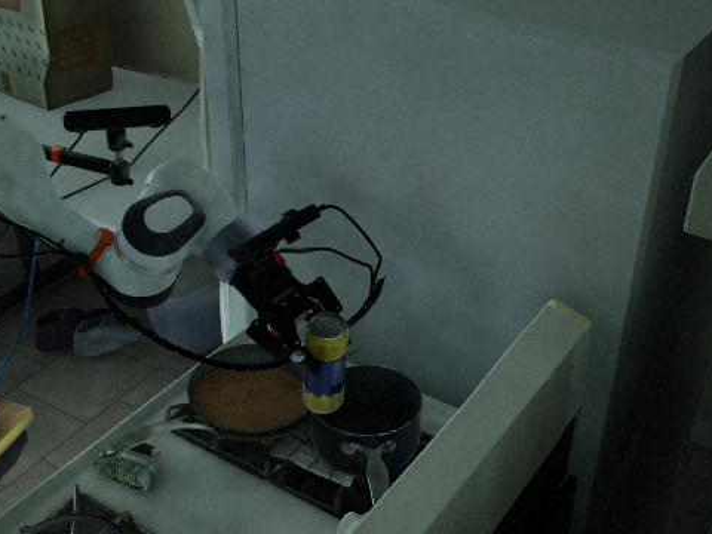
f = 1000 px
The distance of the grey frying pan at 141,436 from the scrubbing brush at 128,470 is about 0.09 m.
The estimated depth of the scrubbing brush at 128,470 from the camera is 1.44 m.
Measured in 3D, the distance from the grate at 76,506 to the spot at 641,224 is 0.85 m.
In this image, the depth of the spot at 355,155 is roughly 1.52 m.
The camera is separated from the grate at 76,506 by 1.38 m.
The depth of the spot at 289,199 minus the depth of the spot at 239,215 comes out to 0.29 m.
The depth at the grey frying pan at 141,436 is 1.38 m.
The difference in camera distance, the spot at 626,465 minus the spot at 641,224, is 0.44 m.
